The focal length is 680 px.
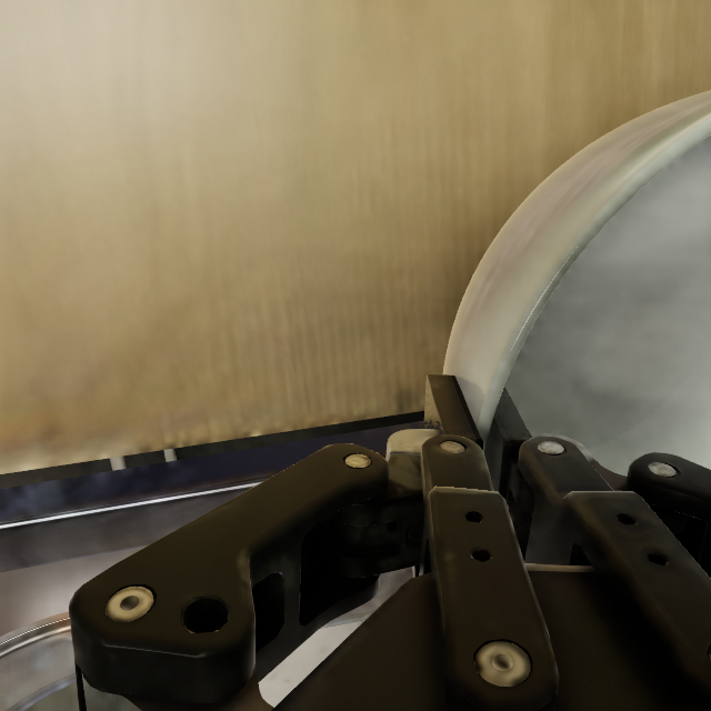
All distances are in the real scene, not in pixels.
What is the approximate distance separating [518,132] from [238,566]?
17.2 centimetres

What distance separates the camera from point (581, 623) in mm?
86

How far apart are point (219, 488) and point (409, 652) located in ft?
0.574

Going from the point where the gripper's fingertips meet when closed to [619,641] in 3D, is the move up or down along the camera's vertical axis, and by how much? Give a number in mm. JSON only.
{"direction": "down", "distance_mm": 20}

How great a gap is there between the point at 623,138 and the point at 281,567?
0.391 ft

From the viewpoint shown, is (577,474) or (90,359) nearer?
(577,474)

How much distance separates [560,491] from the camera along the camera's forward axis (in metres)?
0.112

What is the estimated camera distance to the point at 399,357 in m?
0.235

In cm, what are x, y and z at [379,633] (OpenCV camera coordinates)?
(0.3, 3.4, 8.3)

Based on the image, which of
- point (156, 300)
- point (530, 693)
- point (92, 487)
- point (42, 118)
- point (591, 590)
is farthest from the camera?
point (92, 487)

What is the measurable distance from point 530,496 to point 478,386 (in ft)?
0.097

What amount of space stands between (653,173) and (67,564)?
228mm

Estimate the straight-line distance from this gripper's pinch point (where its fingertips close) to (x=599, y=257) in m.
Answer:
0.073

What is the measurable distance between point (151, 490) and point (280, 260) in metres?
0.098

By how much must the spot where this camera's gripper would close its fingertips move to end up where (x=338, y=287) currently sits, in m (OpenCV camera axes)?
(-0.032, -0.037, 0.050)

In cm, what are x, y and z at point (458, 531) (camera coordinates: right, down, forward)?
(1.4, 2.4, 9.3)

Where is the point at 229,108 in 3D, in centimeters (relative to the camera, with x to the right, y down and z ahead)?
(-3.7, -7.2, 19.9)

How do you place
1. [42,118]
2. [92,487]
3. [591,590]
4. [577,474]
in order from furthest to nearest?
[92,487], [42,118], [577,474], [591,590]

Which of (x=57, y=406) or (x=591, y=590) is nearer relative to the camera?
(x=591, y=590)

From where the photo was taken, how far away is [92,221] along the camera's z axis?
20.4 cm

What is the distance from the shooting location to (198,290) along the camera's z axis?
21.6 cm

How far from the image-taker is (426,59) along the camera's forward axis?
0.666 ft

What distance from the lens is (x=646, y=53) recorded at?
0.213 m

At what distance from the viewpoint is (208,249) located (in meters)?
0.212

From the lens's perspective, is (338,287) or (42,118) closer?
(42,118)

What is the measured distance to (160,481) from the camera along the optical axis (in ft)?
0.825

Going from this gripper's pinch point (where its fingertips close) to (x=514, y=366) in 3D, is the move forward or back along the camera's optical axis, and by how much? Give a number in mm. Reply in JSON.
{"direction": "forward", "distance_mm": 41}
